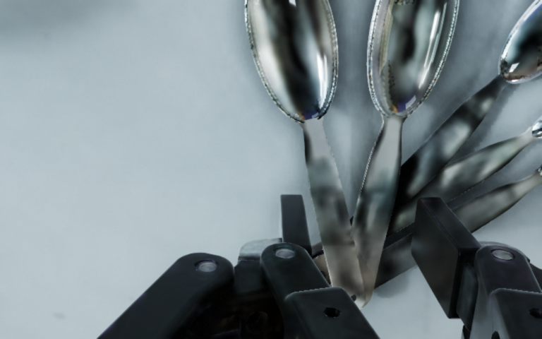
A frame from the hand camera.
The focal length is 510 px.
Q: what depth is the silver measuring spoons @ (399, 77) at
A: Looking through the camera, the silver measuring spoons @ (399, 77) is about 6.5 in away.
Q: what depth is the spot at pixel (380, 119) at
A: Looking through the camera, the spot at pixel (380, 119) is about 6.8 in away.
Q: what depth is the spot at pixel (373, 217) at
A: Looking through the camera, the spot at pixel (373, 217) is about 6.9 in away.
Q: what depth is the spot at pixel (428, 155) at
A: Looking through the camera, the spot at pixel (428, 155) is about 6.8 in away.
